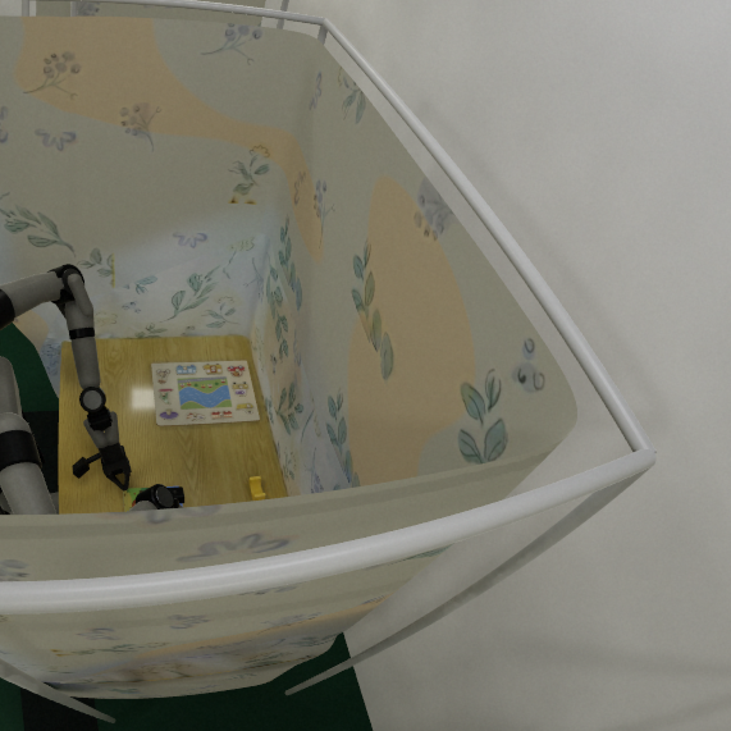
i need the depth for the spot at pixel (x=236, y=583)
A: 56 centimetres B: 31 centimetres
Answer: B
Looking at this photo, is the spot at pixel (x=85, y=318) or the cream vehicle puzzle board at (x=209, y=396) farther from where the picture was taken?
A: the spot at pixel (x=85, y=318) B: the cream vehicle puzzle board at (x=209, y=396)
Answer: B
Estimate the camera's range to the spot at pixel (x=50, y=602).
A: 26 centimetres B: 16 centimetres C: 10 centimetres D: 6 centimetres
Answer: A
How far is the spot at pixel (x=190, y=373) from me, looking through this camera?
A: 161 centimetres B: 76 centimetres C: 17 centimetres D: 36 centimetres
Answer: A
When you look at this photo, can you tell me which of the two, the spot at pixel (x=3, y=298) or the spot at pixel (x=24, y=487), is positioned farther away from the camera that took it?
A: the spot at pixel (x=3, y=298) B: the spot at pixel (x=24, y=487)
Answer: A
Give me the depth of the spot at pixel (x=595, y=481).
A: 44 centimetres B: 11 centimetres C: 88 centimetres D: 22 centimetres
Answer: A
